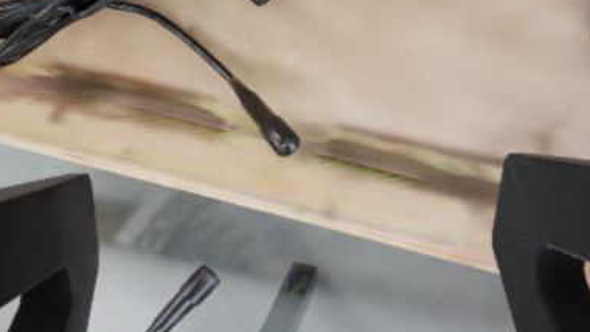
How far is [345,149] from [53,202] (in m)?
0.235

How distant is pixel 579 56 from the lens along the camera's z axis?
0.263 meters

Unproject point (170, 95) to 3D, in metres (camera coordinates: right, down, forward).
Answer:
(-0.057, -0.032, 0.315)

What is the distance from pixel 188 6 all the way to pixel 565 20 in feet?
0.487

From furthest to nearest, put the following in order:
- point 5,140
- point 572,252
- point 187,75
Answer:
1. point 187,75
2. point 5,140
3. point 572,252

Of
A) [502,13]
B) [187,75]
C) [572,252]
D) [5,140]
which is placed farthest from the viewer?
[187,75]

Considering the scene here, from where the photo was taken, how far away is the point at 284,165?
11.60 inches

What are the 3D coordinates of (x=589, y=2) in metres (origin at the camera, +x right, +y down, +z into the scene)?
(0.105, -0.058, 0.254)

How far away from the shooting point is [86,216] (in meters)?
0.090

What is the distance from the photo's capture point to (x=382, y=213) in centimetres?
27.2

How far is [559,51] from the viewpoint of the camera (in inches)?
10.39

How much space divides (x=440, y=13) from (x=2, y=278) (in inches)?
9.16

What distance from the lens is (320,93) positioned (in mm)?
296

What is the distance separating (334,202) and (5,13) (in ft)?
0.515

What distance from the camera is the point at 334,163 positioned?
303mm

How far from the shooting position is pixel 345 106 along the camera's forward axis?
11.64 inches

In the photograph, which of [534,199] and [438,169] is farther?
[438,169]

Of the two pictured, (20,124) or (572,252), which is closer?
(572,252)

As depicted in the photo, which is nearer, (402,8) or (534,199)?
(534,199)

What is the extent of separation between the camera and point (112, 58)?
0.315 m

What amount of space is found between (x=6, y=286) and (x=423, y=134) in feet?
0.799

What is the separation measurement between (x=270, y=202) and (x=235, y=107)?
0.060m

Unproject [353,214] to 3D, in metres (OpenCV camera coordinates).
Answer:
(0.022, 0.019, 0.267)
